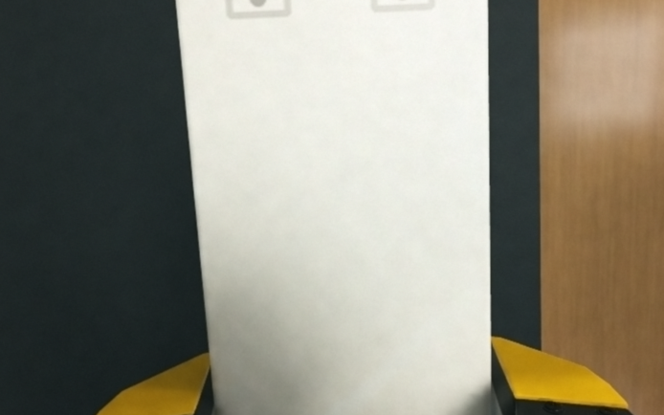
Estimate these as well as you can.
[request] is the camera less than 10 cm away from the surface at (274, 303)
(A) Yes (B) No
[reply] A
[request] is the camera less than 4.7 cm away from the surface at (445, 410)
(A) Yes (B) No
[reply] B
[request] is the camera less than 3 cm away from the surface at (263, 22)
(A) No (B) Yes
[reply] A
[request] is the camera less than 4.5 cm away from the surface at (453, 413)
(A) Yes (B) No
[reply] B
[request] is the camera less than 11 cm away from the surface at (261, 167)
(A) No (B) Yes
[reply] B
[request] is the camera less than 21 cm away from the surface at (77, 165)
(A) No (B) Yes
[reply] A
